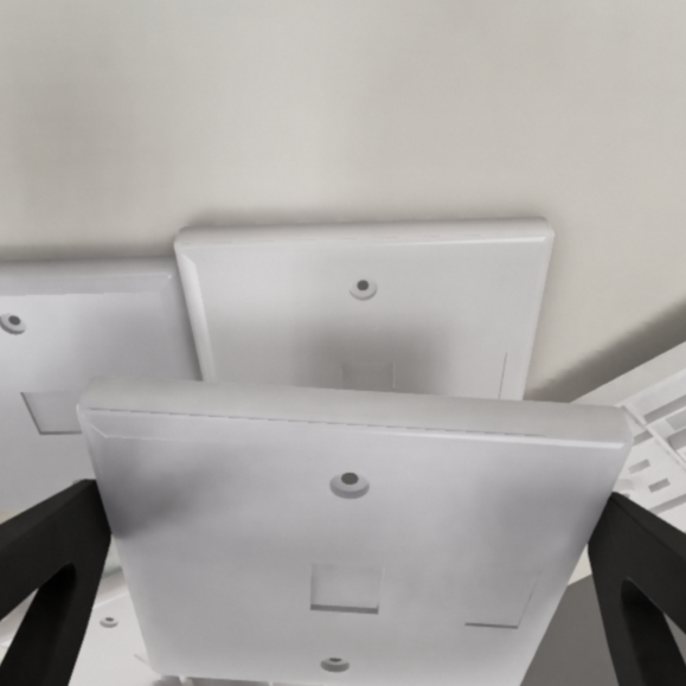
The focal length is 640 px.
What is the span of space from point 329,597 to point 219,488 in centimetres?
3.9

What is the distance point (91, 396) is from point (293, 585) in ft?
0.180

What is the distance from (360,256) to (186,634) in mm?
93

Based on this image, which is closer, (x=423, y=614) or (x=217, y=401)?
(x=217, y=401)

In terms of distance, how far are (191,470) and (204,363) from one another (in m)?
0.067

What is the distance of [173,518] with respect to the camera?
0.371 feet

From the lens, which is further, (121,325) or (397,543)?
(121,325)

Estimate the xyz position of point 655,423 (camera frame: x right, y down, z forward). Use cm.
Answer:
(8.6, 2.2, 17.6)

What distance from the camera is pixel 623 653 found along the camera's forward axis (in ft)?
0.329

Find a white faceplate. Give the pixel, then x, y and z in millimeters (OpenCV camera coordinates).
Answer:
(417, 600), at (15, 51, 126)

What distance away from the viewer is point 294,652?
14.1cm

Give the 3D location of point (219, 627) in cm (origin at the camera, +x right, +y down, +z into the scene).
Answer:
(-2.6, 6.1, 13.5)

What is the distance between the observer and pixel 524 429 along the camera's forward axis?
100mm

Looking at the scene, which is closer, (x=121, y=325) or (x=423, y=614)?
(x=423, y=614)

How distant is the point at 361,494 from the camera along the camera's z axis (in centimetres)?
10.8

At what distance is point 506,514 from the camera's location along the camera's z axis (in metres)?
0.109

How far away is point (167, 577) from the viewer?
12.4 centimetres

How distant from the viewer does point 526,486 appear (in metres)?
0.104
